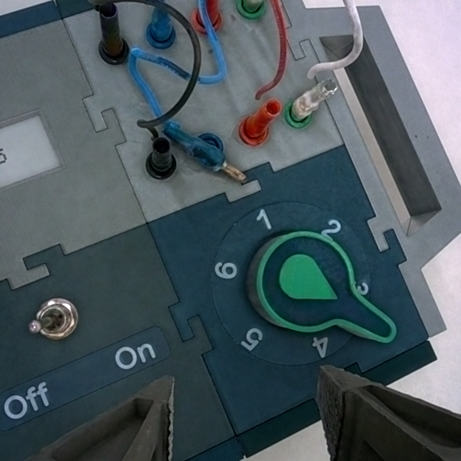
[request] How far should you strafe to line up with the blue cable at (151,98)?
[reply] 0.032 meters to the left.
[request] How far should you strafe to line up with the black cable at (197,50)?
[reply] 0.012 meters to the left.
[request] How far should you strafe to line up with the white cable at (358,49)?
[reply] 0.044 meters to the right.
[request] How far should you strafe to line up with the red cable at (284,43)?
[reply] 0.017 meters to the right.
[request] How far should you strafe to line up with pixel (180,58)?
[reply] 0.021 meters to the left.
